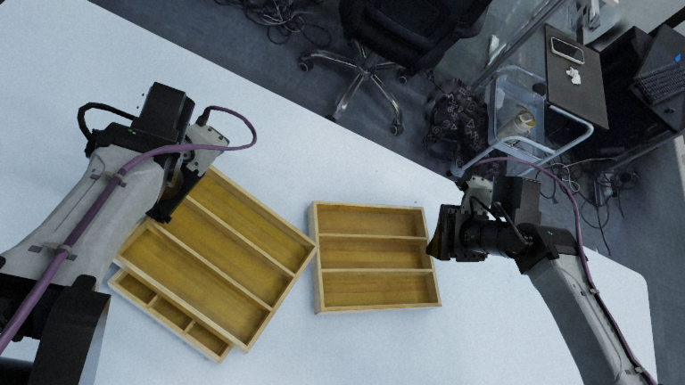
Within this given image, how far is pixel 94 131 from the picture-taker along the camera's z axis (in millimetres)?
429

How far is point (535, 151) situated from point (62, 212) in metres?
1.914

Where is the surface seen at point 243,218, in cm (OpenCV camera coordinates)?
(-17.6, 4.6, 74.4)

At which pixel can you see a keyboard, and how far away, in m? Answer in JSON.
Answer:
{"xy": [650, 86], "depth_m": 1.687}

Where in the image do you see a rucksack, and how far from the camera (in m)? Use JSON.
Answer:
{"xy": [468, 125], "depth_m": 1.951}

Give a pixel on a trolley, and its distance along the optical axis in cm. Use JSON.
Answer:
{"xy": [566, 96], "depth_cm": 155.0}

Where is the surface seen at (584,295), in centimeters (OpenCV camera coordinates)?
(29.9, 12.7, 52.0)

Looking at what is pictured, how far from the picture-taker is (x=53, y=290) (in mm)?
259

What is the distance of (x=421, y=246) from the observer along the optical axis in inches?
35.36

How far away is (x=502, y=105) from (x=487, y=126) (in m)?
0.113

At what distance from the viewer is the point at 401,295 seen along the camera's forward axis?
0.845 m

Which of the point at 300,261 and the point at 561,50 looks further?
the point at 561,50

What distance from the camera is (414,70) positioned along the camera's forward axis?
166.1 centimetres

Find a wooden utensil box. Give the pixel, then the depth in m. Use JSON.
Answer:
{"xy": [392, 273], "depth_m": 0.834}

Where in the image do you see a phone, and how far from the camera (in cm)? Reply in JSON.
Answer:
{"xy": [555, 45], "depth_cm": 164.7}

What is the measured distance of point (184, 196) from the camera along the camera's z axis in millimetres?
601

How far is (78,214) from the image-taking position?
314 mm

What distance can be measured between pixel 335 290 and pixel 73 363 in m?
0.574

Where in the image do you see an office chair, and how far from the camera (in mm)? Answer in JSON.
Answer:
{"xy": [404, 32], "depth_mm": 1501}

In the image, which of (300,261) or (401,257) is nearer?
(300,261)

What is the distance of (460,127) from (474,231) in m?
1.309

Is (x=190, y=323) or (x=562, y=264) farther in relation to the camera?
(x=190, y=323)

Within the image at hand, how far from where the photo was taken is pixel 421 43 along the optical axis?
1522mm
